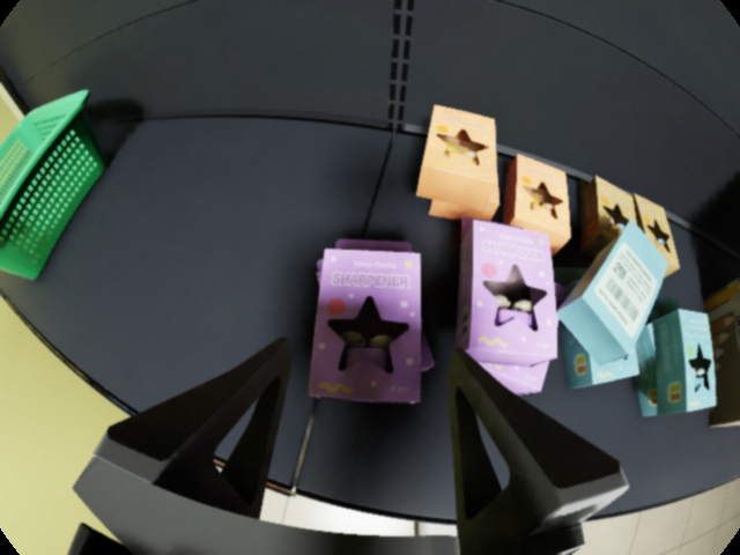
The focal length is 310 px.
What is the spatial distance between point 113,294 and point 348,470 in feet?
0.834

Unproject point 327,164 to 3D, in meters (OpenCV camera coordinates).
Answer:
(-0.039, -0.105, 0.272)

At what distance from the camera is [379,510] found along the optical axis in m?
0.160

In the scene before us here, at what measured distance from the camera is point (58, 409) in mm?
605

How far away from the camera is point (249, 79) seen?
0.908ft

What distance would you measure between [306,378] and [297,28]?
0.298m

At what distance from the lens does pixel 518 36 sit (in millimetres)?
174

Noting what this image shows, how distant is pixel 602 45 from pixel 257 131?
34.8 centimetres

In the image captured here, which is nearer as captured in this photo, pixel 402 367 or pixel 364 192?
pixel 402 367

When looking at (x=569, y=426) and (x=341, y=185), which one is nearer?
(x=569, y=426)

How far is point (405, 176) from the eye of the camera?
0.265 metres

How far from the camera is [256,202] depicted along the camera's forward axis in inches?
10.01

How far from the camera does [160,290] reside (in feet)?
0.721

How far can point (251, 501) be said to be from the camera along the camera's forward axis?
0.075 meters

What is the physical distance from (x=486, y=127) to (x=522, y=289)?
12.6 centimetres

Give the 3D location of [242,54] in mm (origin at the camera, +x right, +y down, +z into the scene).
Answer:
(-135, -234, 246)

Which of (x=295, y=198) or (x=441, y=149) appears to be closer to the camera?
(x=441, y=149)
